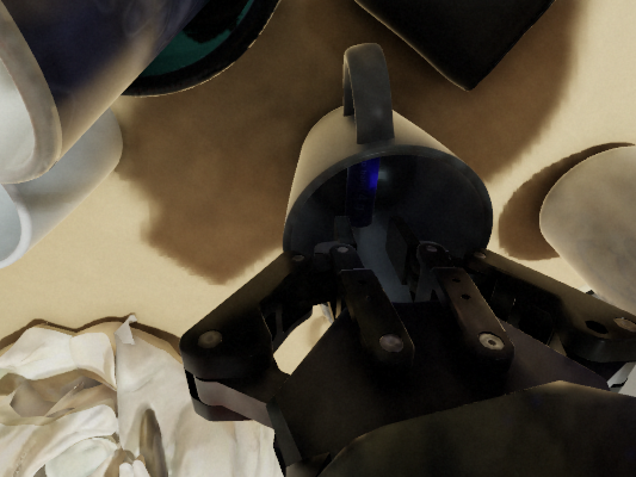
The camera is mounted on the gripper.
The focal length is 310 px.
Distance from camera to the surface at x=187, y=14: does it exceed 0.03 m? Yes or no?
Yes
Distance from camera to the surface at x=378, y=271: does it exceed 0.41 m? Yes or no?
No
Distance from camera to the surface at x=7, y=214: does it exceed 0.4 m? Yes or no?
No
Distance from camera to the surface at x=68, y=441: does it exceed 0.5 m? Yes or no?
No
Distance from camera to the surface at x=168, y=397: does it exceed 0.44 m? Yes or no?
No
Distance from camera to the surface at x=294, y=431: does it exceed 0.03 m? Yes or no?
Yes
